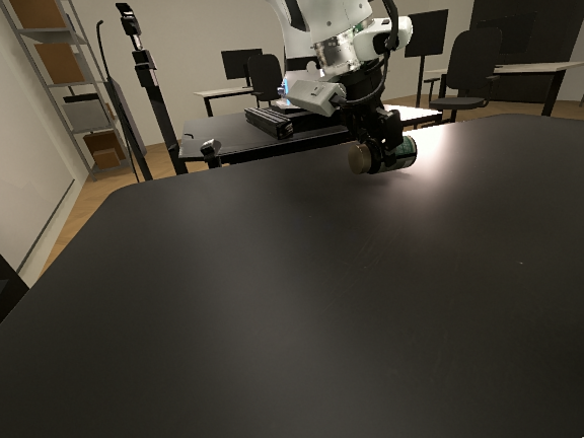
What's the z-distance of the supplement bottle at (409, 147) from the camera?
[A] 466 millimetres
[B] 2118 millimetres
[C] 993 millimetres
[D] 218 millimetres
A
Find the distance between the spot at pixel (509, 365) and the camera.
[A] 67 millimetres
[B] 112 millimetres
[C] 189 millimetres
C
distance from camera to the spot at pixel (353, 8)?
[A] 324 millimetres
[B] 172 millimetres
A
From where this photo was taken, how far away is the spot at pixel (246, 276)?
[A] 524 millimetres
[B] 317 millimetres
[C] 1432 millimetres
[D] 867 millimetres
B
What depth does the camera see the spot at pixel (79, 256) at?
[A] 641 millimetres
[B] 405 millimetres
B
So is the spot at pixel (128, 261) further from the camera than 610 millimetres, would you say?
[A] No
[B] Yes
A
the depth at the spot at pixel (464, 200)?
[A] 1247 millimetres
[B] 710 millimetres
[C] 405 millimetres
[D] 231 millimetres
C
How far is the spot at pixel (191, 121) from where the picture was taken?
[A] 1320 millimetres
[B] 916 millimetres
A
